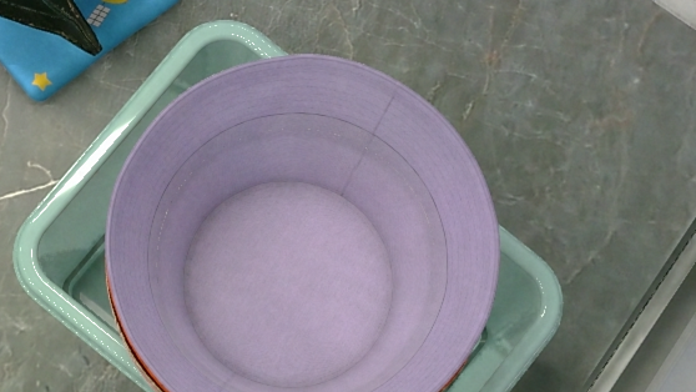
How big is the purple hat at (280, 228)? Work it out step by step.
True size ≈ 23.1 cm
Edges: (162, 110), (441, 389)
Apparent size = sqrt((441 - 162)^2 + (389 - 110)^2) = 395 px
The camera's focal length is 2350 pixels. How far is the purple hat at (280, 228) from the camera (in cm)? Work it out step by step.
Distance from the camera = focal length * true size / apparent size = 2350 * 23.1 / 395 = 137.4 cm
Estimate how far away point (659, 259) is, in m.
1.637
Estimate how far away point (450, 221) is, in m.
1.413
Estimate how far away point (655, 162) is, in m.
1.649
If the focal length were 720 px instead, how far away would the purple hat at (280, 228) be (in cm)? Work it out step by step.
Distance from the camera = focal length * true size / apparent size = 720 * 23.1 / 395 = 42.1 cm
